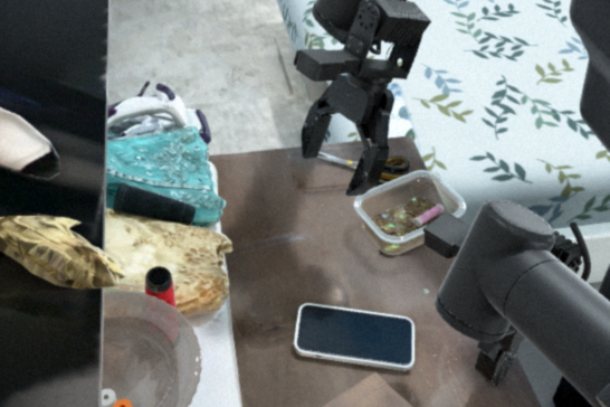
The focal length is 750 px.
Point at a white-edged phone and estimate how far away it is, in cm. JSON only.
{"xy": [349, 340], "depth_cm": 101.7}
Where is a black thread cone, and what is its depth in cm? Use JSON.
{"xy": [159, 209], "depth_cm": 107.9}
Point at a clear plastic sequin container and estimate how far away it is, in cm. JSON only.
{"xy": [437, 187], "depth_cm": 120.5}
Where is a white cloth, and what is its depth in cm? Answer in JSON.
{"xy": [9, 133], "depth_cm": 87.9}
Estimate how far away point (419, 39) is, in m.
1.01
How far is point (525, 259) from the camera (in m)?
0.69
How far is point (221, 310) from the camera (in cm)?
102.1
